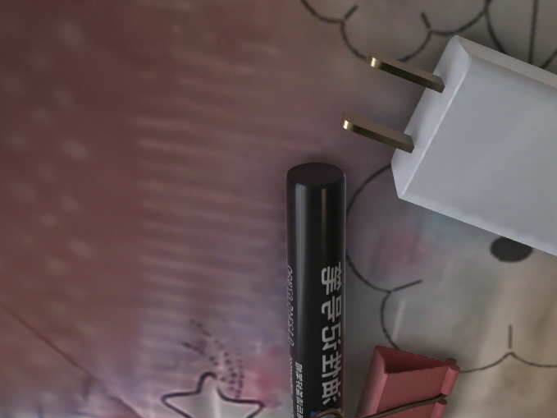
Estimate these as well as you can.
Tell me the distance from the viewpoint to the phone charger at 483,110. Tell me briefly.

The depth of the phone charger at 483,110 is 4.6 in.

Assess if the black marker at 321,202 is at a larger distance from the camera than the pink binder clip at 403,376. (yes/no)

No

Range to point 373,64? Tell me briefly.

Relative to the camera, point 373,64 sits at a depth of 4.8 in.

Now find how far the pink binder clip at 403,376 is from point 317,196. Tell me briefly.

Measured point to point, point 317,196 and the pink binder clip at 403,376 are 2.2 in apart.

